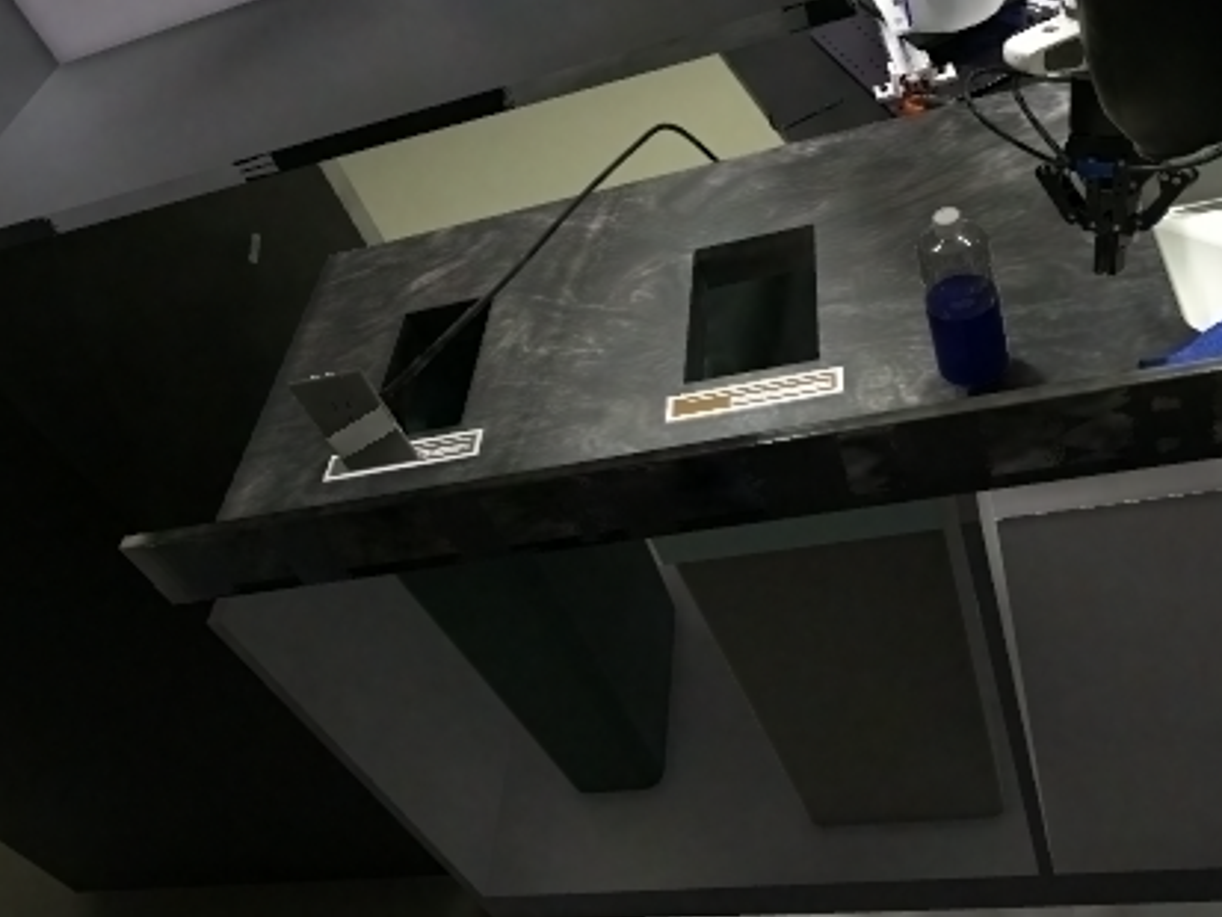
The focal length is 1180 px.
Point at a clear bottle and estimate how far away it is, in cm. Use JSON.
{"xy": [966, 267], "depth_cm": 100.6}
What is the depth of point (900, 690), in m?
1.387
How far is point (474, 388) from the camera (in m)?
1.373
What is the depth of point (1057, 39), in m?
0.929
